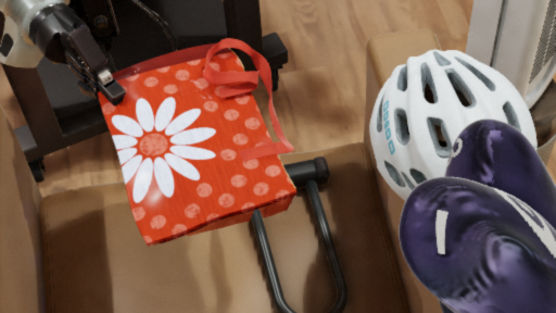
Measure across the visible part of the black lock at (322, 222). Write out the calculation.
Actual span ≈ 24.5 cm
Edges: (304, 160), (346, 304)
Apparent span = √((346 − 304)² + (304 − 160)²) = 150 px
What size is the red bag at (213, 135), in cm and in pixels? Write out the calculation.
Actual span ≈ 22.5 cm
Edges: (120, 163), (277, 117)
Apparent span = √((277 − 120)² + (163 − 117)²) = 164 px
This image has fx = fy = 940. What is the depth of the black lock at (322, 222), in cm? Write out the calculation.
Distance = focal length × actual span / apparent span = 940 × 24.5 / 150 = 153.5 cm
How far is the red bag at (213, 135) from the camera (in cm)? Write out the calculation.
Distance = focal length × actual span / apparent span = 940 × 22.5 / 164 = 129.0 cm
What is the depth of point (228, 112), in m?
1.264
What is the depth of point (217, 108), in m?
1.269
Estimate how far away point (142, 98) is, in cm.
127.6
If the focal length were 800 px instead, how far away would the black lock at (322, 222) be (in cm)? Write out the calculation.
Distance = focal length × actual span / apparent span = 800 × 24.5 / 150 = 130.7 cm
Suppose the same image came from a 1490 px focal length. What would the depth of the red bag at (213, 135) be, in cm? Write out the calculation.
Distance = focal length × actual span / apparent span = 1490 × 22.5 / 164 = 204.4 cm
